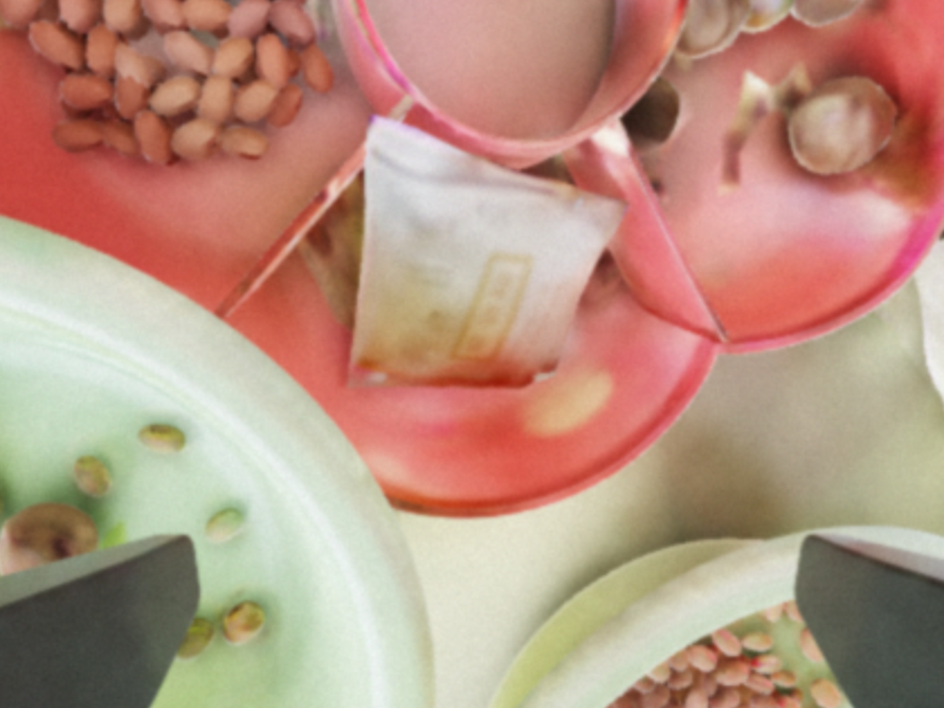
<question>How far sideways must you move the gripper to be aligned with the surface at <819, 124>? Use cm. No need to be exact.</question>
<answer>11 to the right</answer>
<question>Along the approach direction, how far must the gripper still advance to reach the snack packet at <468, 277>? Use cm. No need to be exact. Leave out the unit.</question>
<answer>11</answer>
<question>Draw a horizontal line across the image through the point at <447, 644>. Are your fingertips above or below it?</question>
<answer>Above.</answer>
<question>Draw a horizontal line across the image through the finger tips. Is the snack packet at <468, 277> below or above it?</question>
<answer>Above.</answer>
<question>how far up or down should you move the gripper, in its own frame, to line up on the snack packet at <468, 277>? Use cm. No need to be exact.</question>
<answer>2 up</answer>
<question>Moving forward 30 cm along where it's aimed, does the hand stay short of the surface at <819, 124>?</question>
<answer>No.</answer>
